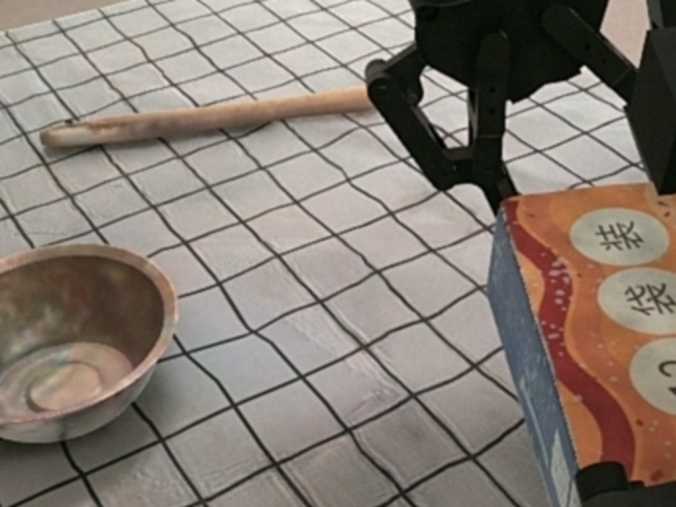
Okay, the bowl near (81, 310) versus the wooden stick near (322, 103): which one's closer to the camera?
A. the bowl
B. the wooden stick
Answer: A
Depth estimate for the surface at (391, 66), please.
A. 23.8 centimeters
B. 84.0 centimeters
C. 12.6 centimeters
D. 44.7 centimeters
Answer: D
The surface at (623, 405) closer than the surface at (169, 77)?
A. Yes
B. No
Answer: A
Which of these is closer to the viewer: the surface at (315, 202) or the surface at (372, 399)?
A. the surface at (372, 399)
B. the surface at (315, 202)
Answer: A
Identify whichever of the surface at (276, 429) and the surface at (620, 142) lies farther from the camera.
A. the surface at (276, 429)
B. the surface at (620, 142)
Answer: B
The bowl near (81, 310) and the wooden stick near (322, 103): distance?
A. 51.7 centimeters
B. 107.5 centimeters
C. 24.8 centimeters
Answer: C
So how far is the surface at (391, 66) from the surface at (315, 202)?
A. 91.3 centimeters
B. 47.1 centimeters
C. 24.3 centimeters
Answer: C
